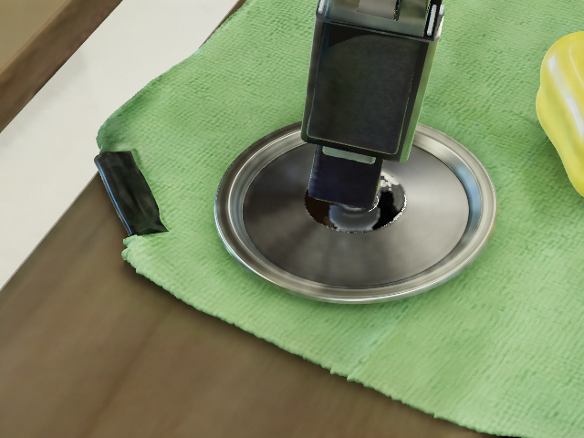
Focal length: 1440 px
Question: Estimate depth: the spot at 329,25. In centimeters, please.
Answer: Approx. 36.9 centimeters.

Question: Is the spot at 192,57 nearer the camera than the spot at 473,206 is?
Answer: No.

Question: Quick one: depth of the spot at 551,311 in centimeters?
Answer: Approx. 46.7 centimeters.

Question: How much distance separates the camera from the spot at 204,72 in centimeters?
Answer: Approx. 57.2 centimeters.

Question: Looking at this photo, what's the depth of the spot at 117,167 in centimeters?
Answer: Approx. 52.6 centimeters.

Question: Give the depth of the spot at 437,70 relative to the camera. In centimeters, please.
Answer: Approx. 56.2 centimeters.

